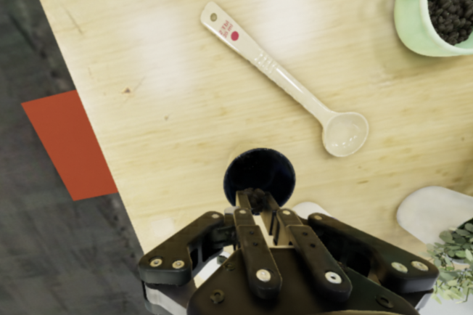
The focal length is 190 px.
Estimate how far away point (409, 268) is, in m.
0.08
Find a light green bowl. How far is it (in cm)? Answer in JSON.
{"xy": [406, 0], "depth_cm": 22.3}
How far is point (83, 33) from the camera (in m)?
0.27
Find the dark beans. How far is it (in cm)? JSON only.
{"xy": [455, 5], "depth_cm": 23.8}
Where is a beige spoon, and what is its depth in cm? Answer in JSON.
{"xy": [345, 141], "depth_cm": 31.0}
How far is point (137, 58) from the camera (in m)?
0.28
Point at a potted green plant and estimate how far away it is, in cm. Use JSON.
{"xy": [447, 232], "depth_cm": 26.5}
